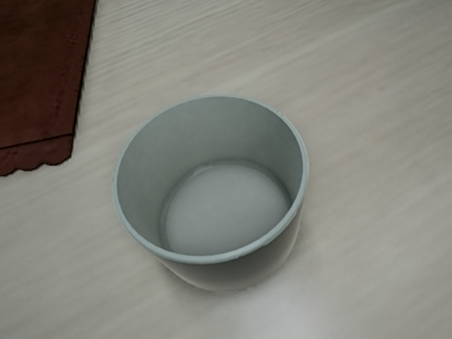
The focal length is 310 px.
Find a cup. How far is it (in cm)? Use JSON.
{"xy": [189, 211], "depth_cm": 12.5}
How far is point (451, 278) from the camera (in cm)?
11.2
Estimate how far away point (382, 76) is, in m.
0.160
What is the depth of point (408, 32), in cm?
17.5
